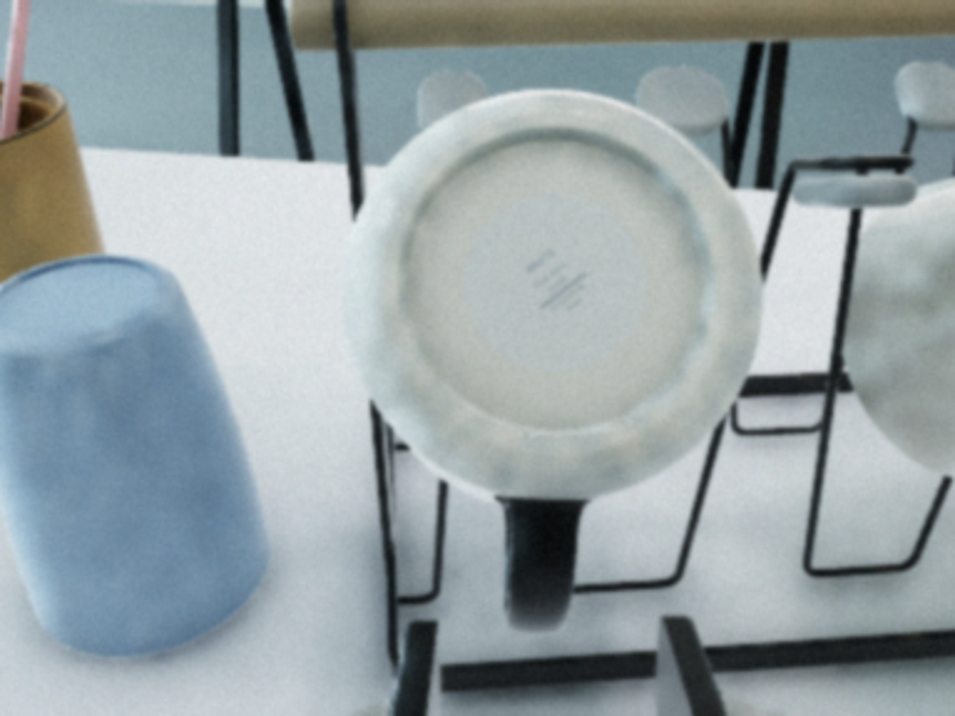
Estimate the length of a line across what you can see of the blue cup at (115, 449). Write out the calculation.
Real span ≈ 12.2 cm
Opposite edges: (62, 261), (172, 648)
Span in the image = √((172 − 62)² + (648 − 261)²) = 402 px
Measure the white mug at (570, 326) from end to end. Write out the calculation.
Real span ≈ 8.4 cm
Opposite edges: (446, 117), (658, 474)
Span in the image = √((658 − 446)² + (474 − 117)²) = 415 px
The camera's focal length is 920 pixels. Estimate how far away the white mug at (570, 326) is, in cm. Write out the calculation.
Depth = focal length × real span ÷ span in the image = 920 × 8.4 ÷ 415 = 18.6 cm
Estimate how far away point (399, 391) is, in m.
0.179
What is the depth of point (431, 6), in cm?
22.1
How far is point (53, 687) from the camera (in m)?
0.276
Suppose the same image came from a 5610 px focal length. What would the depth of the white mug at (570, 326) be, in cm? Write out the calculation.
Depth = focal length × real span ÷ span in the image = 5610 × 8.4 ÷ 415 = 113.6 cm
